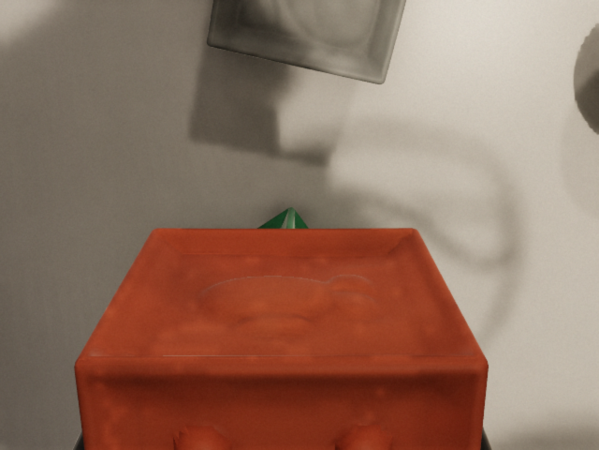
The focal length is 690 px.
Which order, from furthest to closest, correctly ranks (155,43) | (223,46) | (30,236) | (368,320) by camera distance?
(30,236), (155,43), (223,46), (368,320)

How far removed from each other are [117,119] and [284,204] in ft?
0.242

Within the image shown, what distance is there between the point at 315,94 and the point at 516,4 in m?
0.080

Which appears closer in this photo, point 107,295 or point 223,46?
point 223,46

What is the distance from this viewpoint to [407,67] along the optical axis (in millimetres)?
260

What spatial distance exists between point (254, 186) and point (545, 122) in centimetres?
11.6

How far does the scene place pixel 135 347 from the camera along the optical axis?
3.80 inches

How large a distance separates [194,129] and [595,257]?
0.562ft

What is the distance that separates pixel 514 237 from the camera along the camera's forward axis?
0.282 m

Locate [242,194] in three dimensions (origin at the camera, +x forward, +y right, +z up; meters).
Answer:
(0.278, -0.023, 0.012)

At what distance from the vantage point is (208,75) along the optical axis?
0.862 ft

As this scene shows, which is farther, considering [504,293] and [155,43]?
[504,293]

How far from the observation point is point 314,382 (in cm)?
9.0

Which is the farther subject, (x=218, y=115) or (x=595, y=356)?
(x=595, y=356)

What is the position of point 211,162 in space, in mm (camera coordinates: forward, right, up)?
(274, -35, 25)

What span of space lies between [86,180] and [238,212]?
2.45 inches

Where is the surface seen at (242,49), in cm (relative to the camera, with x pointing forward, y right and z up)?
(20.6, -1.7, 5.3)

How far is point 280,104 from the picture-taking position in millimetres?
266

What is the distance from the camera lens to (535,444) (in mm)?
315

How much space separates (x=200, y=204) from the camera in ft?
0.918

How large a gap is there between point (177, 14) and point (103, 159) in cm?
6.4

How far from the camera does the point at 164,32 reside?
258 millimetres

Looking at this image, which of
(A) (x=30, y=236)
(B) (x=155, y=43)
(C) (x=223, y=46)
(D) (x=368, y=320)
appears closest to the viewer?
(D) (x=368, y=320)
